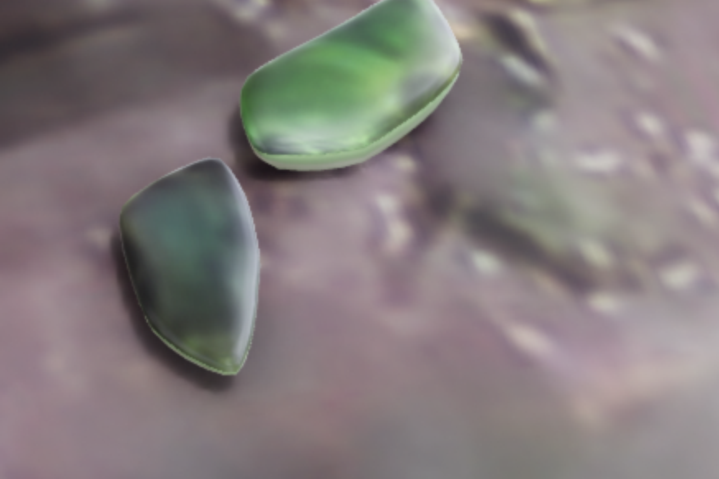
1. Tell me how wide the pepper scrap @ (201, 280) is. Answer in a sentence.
The estimated width of the pepper scrap @ (201, 280) is 23 mm.
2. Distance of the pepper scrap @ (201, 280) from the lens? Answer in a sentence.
Measured from the camera, the pepper scrap @ (201, 280) is 503 mm away.
